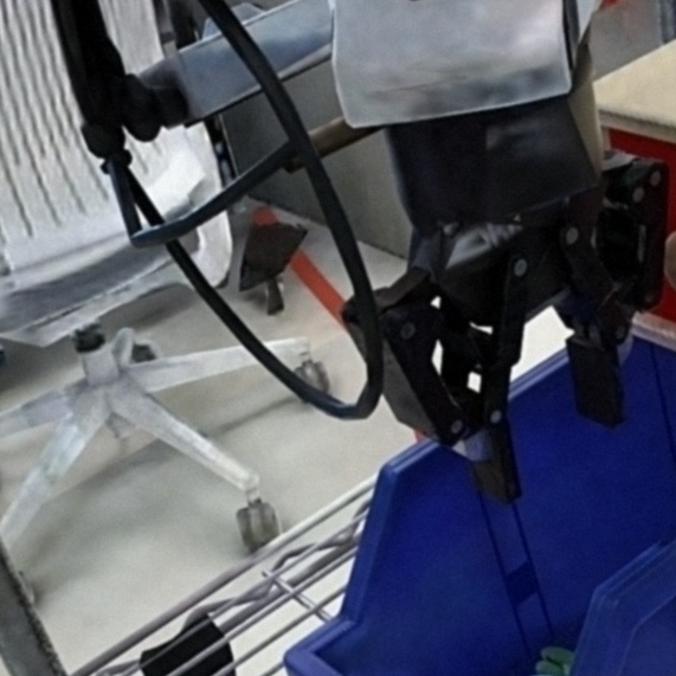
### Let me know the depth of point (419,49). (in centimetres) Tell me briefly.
The photo places point (419,49) at a depth of 36.2 centimeters.

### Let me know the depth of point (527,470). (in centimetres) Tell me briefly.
The photo places point (527,470) at a depth of 60.6 centimeters.

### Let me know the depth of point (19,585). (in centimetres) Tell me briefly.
The photo places point (19,585) at a depth of 64.0 centimeters.

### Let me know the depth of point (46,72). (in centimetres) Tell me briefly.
The photo places point (46,72) at a depth of 173.8 centimeters.

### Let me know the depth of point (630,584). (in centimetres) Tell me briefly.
The photo places point (630,584) at a depth of 46.5 centimeters.

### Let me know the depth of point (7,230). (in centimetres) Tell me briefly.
The photo places point (7,230) at a depth of 182.7 centimeters.

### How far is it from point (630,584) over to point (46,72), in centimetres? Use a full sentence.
Taking depth into account, point (630,584) and point (46,72) are 142.0 centimeters apart.

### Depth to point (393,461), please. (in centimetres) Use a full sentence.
The estimated depth of point (393,461) from the camera is 56.7 centimeters.

